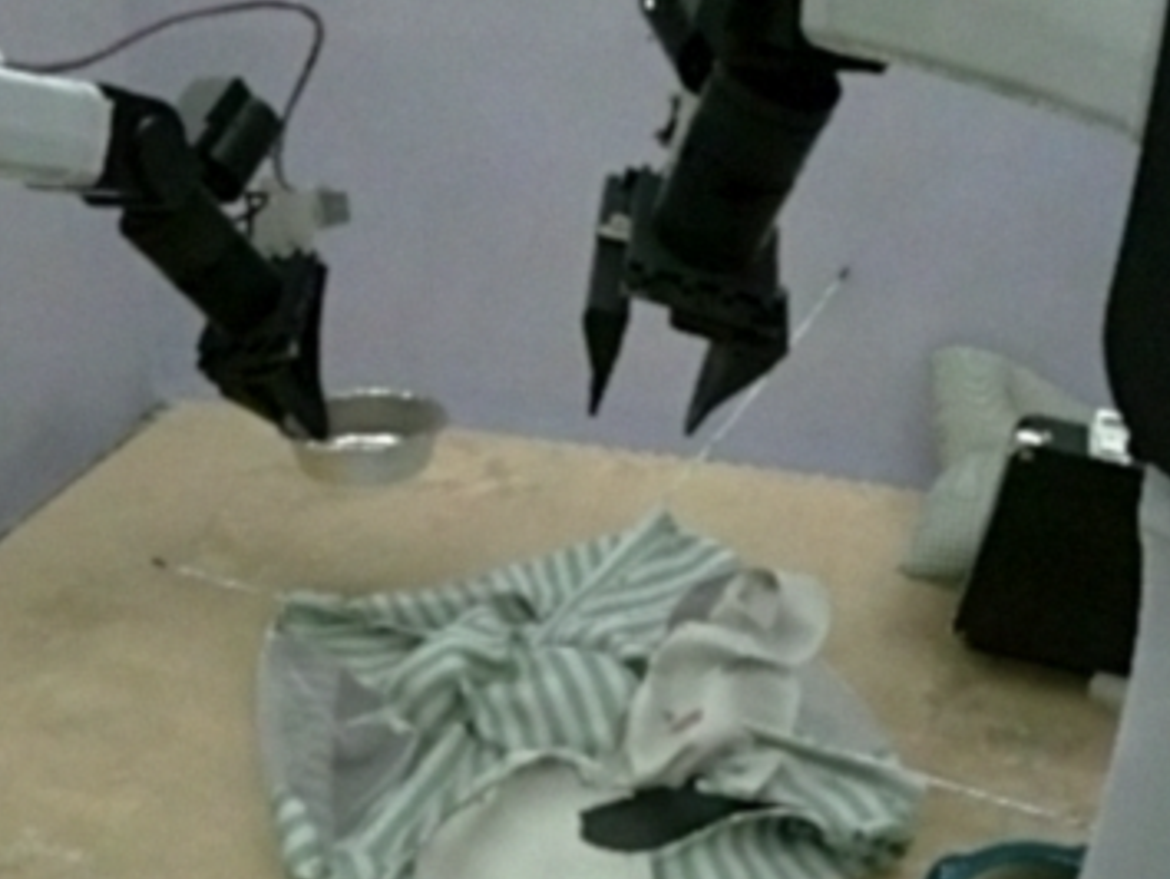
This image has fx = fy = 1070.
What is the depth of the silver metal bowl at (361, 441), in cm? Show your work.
True size ≈ 9.8 cm
Edge pixels: (284, 439), (435, 439)
Apparent size = 435 - 284 = 151 px
Depth = focal length × true size / apparent size = 1070 × 9.8 / 151 = 69.4 cm
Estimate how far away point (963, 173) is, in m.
0.872
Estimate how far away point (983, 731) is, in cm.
69.1
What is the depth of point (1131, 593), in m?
0.629
